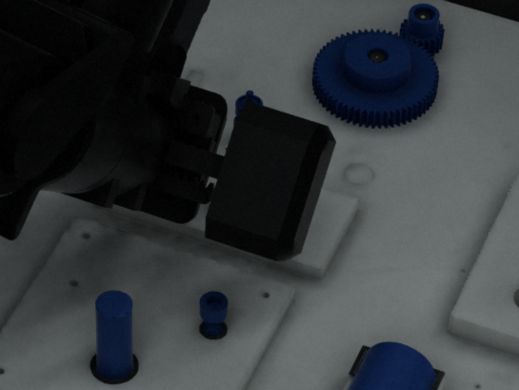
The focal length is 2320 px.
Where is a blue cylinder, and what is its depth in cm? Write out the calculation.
Location: (108, 343)
Endpoints: (96, 335), (132, 334)
Apparent span = √((132 - 96)² + (335 - 334)²) = 36 px
True span ≈ 1.6 cm
Distance = focal length · true span / apparent span = 2320 · 1.6 / 36 = 103.1 cm
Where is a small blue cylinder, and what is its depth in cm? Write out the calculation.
Location: (213, 300)
Endpoints: (199, 312), (227, 315)
Apparent span = √((227 - 199)² + (315 - 312)²) = 28 px
True span ≈ 1.3 cm
Distance = focal length · true span / apparent span = 2320 · 1.3 / 28 = 107.7 cm
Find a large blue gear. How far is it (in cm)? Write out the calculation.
Location: (335, 73)
Endpoints: (312, 74), (438, 83)
Apparent span = √((438 - 312)² + (83 - 74)²) = 126 px
True span ≈ 6.2 cm
Distance = focal length · true span / apparent span = 2320 · 6.2 / 126 = 114.2 cm
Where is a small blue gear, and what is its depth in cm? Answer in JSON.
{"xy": [431, 33], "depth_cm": 117.2}
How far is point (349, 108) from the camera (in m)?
1.140
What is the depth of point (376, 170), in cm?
112.6
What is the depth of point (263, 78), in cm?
116.7
